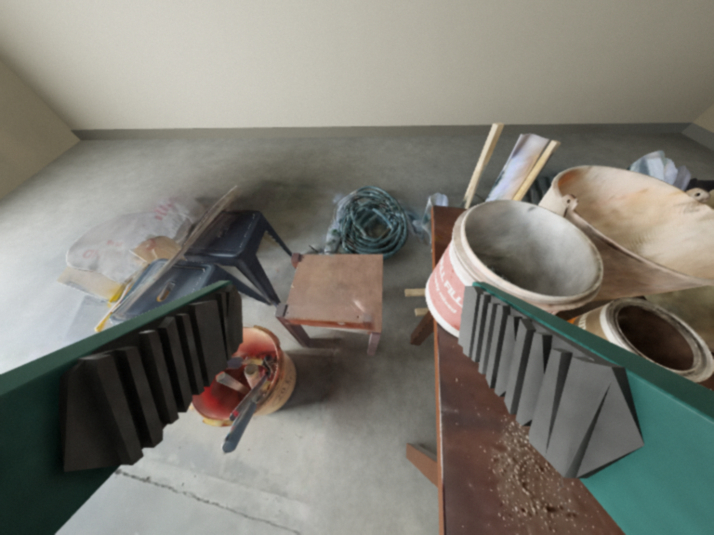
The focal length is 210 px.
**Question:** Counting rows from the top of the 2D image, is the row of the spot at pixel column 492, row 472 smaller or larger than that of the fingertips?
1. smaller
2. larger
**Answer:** 2

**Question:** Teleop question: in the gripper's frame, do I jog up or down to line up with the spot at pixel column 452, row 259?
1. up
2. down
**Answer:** 2

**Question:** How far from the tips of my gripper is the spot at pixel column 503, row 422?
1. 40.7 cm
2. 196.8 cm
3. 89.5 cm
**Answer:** 1

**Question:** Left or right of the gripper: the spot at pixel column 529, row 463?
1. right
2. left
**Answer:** 1

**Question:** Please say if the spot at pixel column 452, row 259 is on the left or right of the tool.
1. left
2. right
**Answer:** 2

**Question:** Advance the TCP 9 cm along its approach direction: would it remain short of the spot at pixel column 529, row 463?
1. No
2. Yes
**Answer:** 2

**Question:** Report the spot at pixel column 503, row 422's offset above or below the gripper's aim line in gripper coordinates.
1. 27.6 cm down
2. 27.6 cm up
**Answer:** 1

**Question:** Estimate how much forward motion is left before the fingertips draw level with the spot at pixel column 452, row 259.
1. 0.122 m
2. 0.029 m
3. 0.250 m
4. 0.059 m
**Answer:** 3

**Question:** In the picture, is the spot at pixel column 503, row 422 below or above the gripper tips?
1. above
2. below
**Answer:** 2

